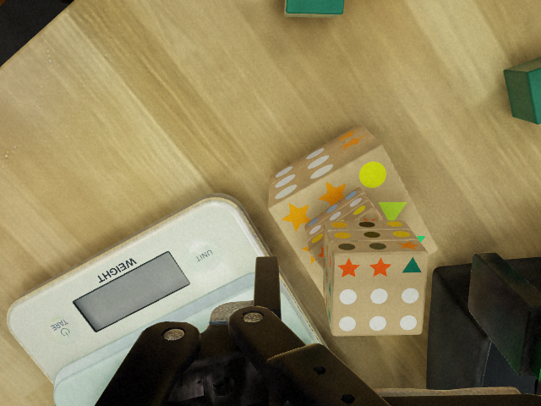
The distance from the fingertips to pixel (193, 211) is 11.2 centimeters.
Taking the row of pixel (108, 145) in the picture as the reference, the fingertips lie below it.
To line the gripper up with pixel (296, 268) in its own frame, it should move 2.1 centimeters left and 4.6 centimeters down.
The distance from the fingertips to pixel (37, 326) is 19.9 centimeters.
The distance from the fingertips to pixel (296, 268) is 11.2 centimeters.
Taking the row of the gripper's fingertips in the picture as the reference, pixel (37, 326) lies below it.
